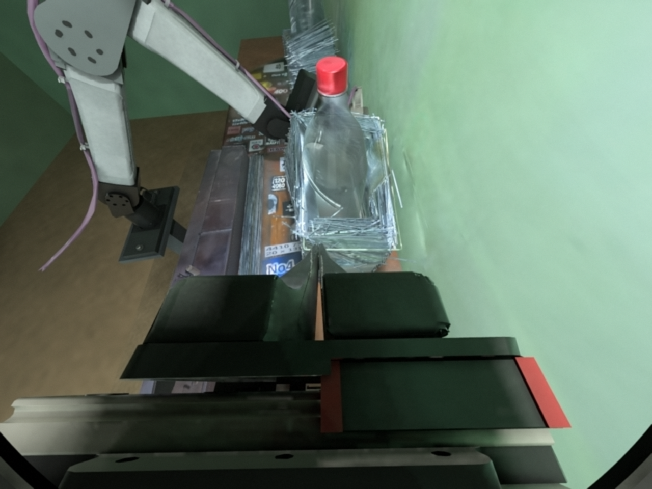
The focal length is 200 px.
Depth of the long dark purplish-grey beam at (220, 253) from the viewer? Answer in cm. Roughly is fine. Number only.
41
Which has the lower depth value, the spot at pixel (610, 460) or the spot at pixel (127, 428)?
spot at pixel (127, 428)
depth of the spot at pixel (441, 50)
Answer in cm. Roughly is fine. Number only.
24
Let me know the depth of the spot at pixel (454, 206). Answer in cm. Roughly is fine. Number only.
24
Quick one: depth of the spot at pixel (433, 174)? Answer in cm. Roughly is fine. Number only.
28
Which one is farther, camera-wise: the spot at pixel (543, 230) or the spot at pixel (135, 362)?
spot at pixel (543, 230)
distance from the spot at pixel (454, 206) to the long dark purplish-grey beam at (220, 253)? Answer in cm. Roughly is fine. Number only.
41
